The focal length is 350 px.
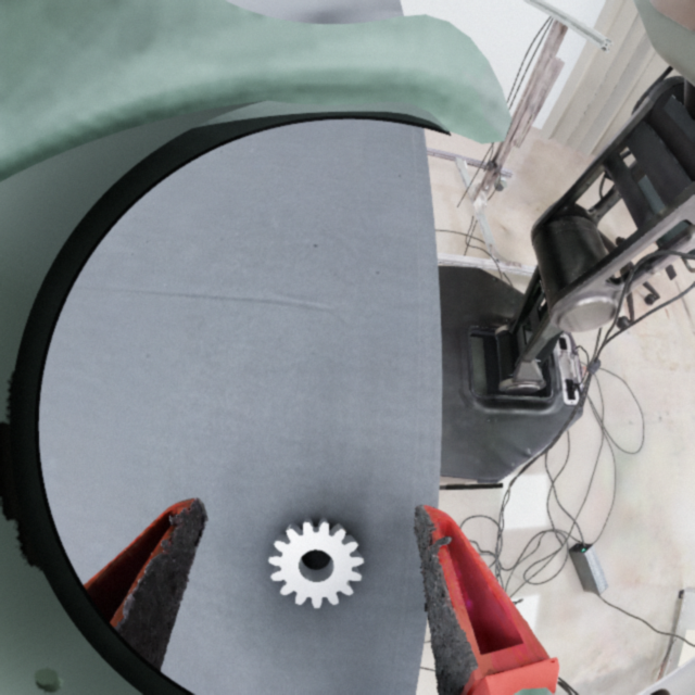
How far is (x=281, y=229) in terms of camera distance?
23.6 centimetres

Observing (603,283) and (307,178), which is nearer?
(307,178)

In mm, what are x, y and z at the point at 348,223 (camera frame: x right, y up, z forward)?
(0, 90, 244)

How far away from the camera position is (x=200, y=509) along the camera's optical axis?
0.298ft

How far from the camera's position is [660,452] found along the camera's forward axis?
1.12m

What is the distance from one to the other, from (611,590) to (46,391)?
1.72 metres

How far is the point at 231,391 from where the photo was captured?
7.40 inches

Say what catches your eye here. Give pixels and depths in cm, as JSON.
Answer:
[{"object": "silver gear", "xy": [308, 577], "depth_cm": 13.6}, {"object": "power adapter", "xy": [588, 554], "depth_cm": 85.9}]

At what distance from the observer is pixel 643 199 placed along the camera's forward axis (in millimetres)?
290

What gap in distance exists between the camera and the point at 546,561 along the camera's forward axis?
931 mm

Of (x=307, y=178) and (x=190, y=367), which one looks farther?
(x=307, y=178)

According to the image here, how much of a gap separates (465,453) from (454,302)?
40.3 centimetres

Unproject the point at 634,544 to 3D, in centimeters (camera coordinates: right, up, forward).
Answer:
(120.1, -82.4, 95.0)

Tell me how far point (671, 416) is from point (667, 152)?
1673 mm

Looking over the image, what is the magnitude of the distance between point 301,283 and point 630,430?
1621mm

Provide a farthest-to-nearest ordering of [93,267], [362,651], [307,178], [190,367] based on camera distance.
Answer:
[307,178], [93,267], [190,367], [362,651]

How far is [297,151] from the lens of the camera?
27.5cm

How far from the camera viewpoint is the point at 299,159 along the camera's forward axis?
10.65 inches
